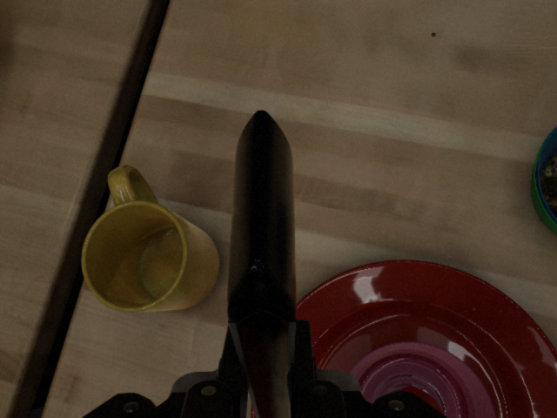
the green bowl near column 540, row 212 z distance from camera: 41.4cm
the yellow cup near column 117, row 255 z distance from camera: 44.2cm
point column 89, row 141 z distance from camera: 52.6cm
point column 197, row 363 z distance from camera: 46.3cm
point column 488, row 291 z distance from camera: 41.1cm
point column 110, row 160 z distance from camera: 55.1cm
